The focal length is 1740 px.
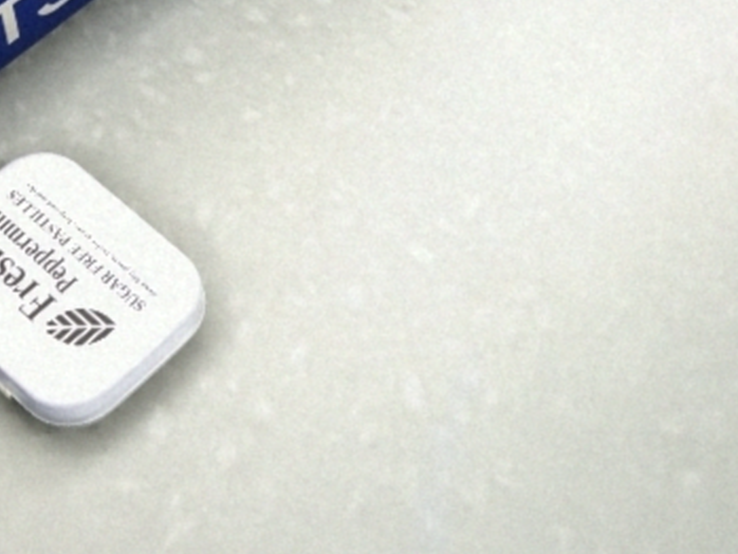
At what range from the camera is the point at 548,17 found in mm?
443

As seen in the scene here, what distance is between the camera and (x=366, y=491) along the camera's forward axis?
1.242 ft

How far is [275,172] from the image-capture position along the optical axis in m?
0.417

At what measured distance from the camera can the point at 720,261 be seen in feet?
1.345

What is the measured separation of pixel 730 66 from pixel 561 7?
0.045 meters

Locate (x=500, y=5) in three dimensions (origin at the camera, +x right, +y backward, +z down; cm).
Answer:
(3.3, -44.5, -6.9)

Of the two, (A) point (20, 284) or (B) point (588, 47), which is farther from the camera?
(B) point (588, 47)

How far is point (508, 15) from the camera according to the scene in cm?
44.3

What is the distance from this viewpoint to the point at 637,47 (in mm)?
439

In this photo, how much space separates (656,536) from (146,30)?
176 mm

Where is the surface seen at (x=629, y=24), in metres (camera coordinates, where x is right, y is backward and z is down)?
(0.066, -0.443, -0.064)

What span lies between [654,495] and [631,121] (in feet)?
0.320

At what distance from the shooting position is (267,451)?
1.254 feet

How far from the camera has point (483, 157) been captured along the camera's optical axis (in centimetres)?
42.2

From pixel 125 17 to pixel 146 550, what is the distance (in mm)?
142

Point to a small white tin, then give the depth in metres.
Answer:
(41,261), 0.386 metres
